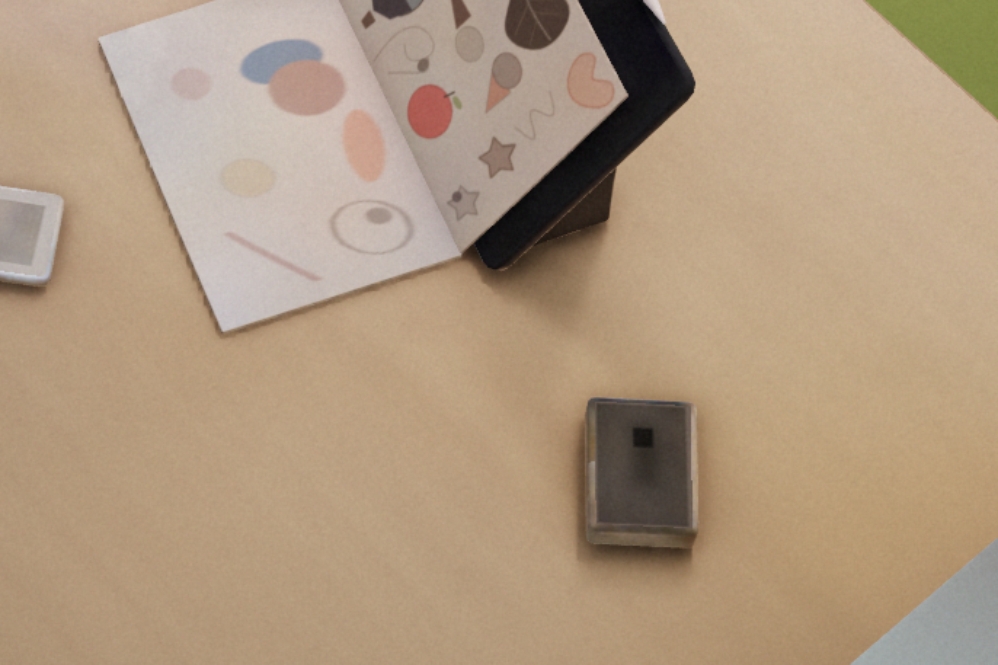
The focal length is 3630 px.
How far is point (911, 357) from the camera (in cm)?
212.8
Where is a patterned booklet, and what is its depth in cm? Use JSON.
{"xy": [431, 31], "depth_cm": 217.9}
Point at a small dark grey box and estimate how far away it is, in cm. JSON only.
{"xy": [651, 507], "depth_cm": 203.7}
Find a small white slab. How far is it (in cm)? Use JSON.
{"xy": [19, 226], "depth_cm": 211.9}
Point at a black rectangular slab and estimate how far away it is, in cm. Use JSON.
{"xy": [614, 5], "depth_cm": 209.0}
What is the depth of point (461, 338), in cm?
211.2
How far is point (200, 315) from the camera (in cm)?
210.7
